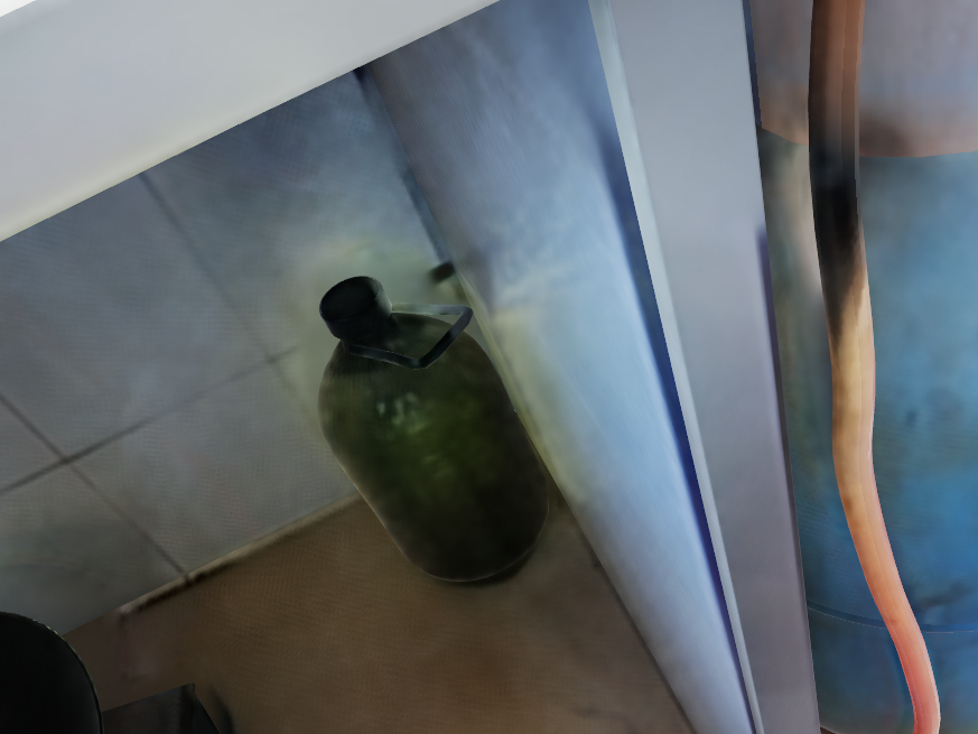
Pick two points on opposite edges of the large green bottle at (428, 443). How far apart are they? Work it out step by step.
Actual size ≈ 14.8 cm
Edges: (349, 479), (512, 407)
Size in the image = √((512 - 349)² + (479 - 407)²) = 178 px
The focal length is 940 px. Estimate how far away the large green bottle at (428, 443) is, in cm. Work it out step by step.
Distance from the camera = focal length × actual size / size in the image = 940 × 14.8 / 178 = 78.2 cm
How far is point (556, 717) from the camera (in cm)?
76.7
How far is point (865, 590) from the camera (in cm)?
50.5
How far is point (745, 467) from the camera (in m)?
0.252
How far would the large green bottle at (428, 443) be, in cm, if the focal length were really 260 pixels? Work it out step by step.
Distance from the camera = focal length × actual size / size in the image = 260 × 14.8 / 178 = 21.6 cm
